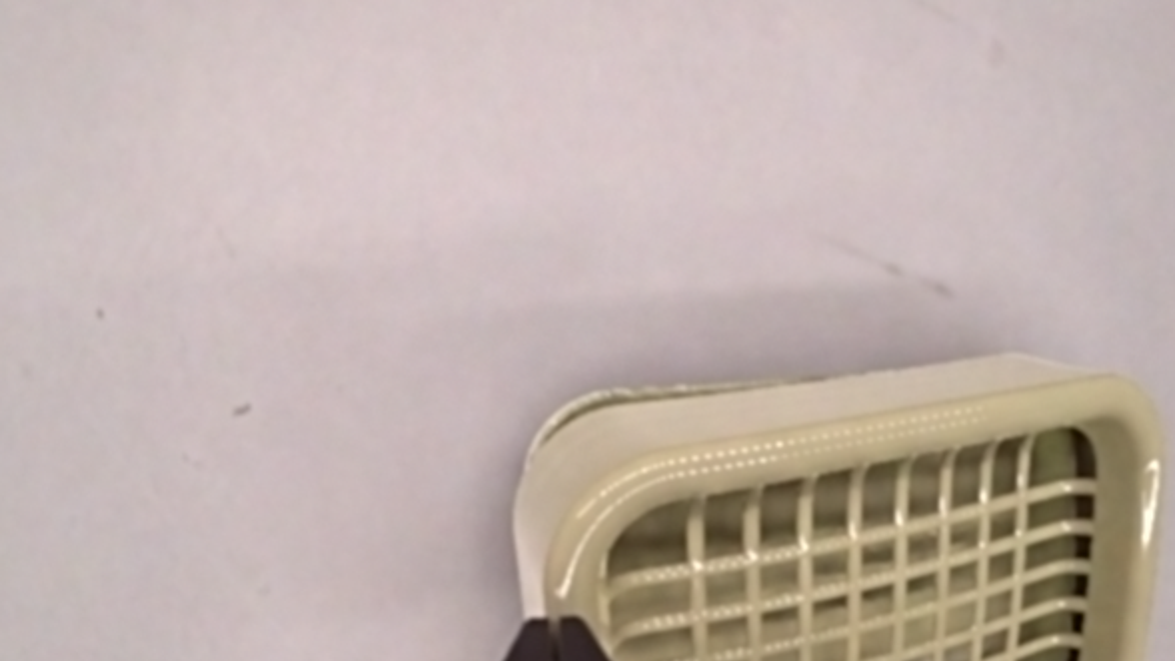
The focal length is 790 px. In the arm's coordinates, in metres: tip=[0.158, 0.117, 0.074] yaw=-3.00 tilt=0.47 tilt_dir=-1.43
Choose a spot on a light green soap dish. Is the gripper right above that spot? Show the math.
Light green soap dish: pixel (616, 452)
Where the gripper would land: (555, 642)
Gap right in the image: about 0.010 m
Gap up in the image: about 0.027 m
Image right, in the arm's axes = (cos(yaw), sin(yaw)) = (cos(-3.00), sin(-3.00)) = (-0.990, -0.141)
Image up, in the arm's axes = (-sin(yaw), cos(yaw)) = (0.141, -0.990)
Move = gap right * image right + gap up * image up = 0.010 * (-0.990, -0.141) + 0.027 * (0.141, -0.990) = (-0.006, -0.028) m
Goal = tip + move = (0.158, 0.117) + (-0.006, -0.028) = (0.152, 0.089) m
Length of the move = sqrt((-0.006)^2 + (-0.028)^2) = 0.029 m
Lined up (within 0.02 m)? 0.029 >= 0.02, so no
